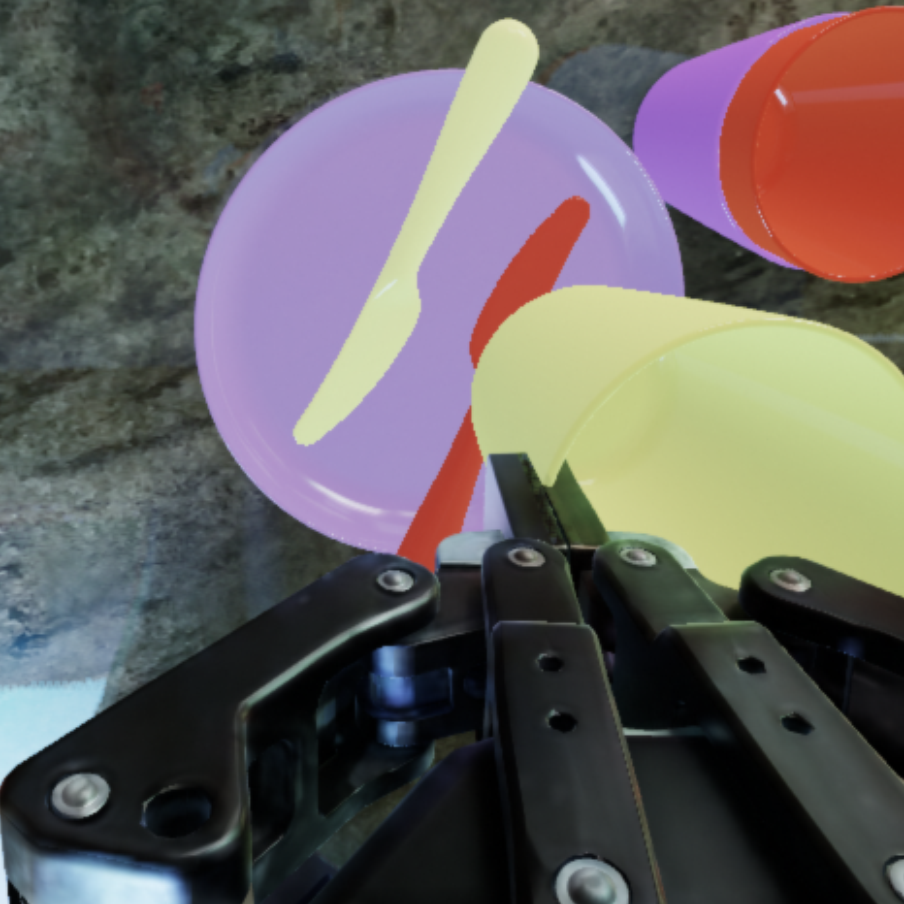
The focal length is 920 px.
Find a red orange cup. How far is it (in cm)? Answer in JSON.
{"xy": [815, 179], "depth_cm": 32.6}
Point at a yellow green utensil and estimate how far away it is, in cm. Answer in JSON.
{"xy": [456, 146], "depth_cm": 31.7}
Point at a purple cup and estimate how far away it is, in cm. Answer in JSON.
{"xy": [681, 171], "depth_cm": 30.1}
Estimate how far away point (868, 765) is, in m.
0.08
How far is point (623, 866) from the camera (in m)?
0.07
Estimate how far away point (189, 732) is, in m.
0.09
